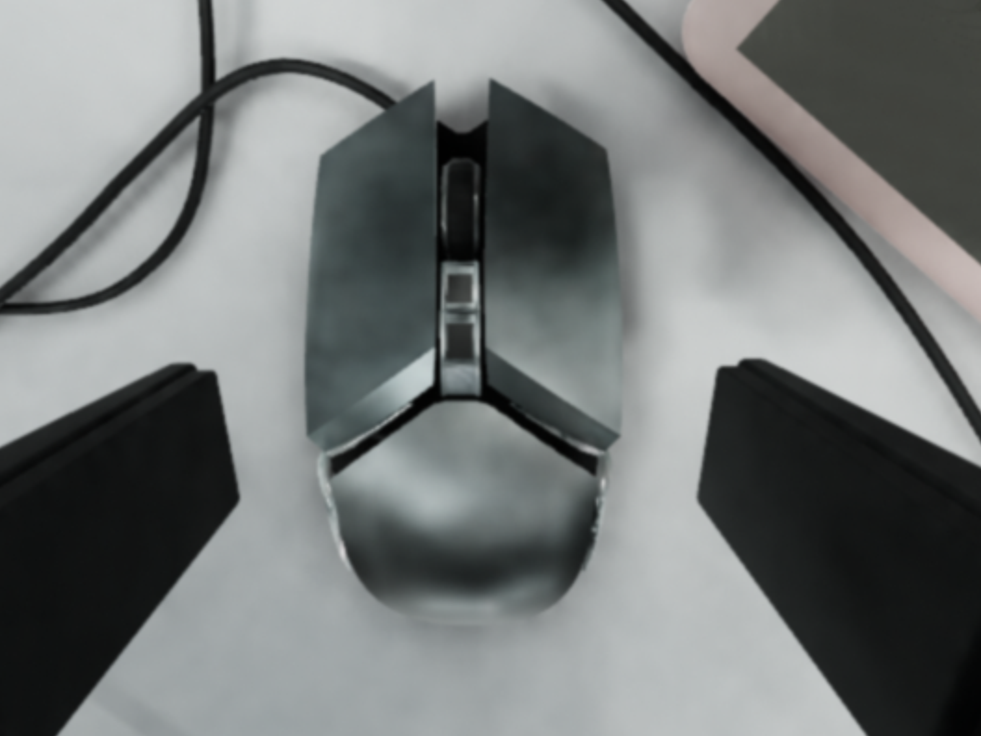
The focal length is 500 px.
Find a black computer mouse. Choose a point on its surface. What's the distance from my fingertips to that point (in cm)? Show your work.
Where the fingertips would meet: pixel (464, 437), depth ≈ 7.5 cm
Black computer mouse: pixel (506, 222), depth ≈ 9.5 cm
Forward = object depth − fingertip depth = 9.5 − 7.5 = 2.0 cm
Right of the fingertips ≈ 0.8 cm
Down from the fingertips ≈ -3.8 cm
Total distance = √(forward² + right² + down²) = √(2.0² + 0.8² + (-3.8)²) = 4.4 cm
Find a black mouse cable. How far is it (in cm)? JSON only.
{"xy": [4, 292], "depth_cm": 12.0}
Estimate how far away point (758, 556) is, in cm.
6.0
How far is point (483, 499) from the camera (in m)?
0.095
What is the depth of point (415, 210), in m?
0.096
